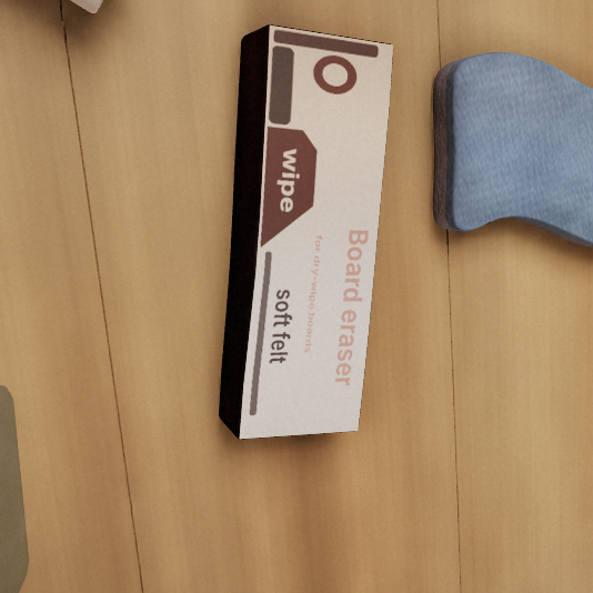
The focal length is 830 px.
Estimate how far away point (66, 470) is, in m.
0.330
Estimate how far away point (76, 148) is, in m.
0.308
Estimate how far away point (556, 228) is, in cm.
37.4
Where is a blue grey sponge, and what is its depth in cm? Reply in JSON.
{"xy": [554, 173], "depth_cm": 36.6}
